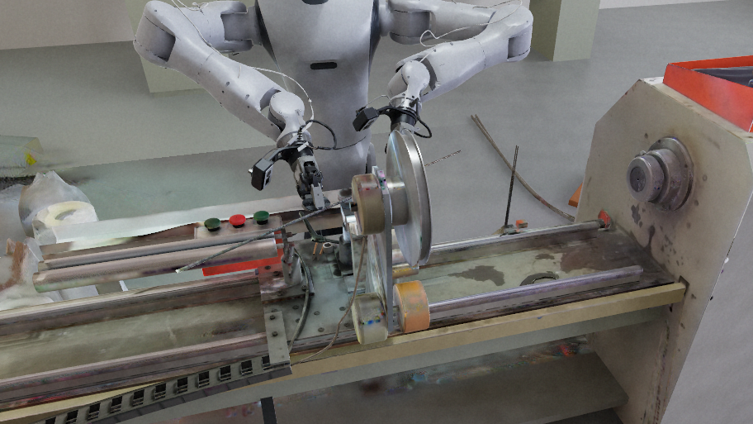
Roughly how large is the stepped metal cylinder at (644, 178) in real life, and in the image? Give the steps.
True span ~ 11.9 cm
Edges: (644, 155), (644, 201)
Apparent span = 201 - 155 = 46 px
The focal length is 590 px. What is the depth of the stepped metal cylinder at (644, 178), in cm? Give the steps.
Depth = focal length * true span / apparent span = 590 * 11.9 / 46 = 152.6 cm
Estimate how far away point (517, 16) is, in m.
1.474
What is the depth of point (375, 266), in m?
1.206
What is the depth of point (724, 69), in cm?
157.8
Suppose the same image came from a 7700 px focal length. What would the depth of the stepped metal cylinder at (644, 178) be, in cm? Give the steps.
Depth = focal length * true span / apparent span = 7700 * 11.9 / 46 = 1992.0 cm
